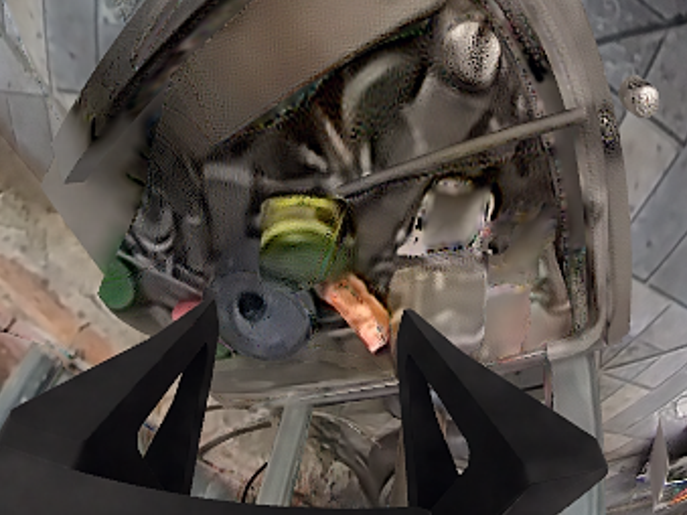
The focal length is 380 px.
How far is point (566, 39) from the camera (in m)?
0.088
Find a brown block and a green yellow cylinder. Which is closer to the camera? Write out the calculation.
Brown block: at (369, 7), depth ≈ 10.5 cm
Green yellow cylinder: at (296, 252), depth ≈ 17.2 cm
Depths: 10.5 < 17.2
Closer: brown block
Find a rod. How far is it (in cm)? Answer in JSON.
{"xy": [558, 124], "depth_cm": 10.4}
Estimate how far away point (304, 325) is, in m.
0.223
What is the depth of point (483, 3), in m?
0.108
